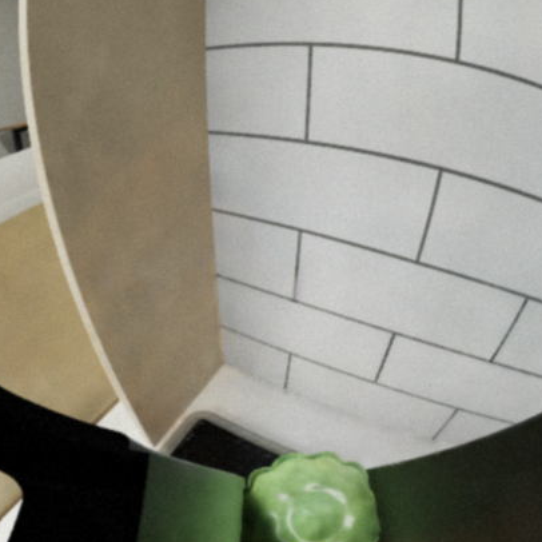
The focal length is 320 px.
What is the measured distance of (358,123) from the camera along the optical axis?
0.10 meters

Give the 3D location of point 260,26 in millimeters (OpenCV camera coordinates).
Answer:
(-3, -90, 95)

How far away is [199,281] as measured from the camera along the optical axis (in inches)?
6.16

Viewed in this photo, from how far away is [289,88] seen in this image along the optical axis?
105 millimetres

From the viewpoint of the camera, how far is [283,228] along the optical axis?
0.450 ft

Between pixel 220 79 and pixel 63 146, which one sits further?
pixel 220 79

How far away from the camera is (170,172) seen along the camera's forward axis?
0.12 metres

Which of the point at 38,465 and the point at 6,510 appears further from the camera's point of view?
the point at 6,510

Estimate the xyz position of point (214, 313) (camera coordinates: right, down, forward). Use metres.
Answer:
(-0.032, 0.024, 0.179)

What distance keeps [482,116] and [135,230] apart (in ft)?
0.41

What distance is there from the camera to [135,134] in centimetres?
9.5

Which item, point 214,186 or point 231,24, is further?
point 214,186

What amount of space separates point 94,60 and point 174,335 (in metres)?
0.12

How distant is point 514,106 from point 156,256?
140 millimetres

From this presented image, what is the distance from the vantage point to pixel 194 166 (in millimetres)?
128

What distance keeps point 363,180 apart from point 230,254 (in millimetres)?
76

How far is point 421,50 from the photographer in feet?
0.26

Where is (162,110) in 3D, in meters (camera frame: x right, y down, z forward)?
(-0.039, -0.057, 0.101)

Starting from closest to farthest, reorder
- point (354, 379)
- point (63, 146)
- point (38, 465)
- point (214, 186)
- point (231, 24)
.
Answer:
point (38, 465) < point (63, 146) < point (231, 24) < point (214, 186) < point (354, 379)

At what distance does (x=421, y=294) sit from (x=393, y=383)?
57 mm

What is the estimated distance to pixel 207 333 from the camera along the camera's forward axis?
0.18m

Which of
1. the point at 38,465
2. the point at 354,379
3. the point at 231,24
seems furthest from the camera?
the point at 354,379

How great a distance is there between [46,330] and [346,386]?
0.515 ft
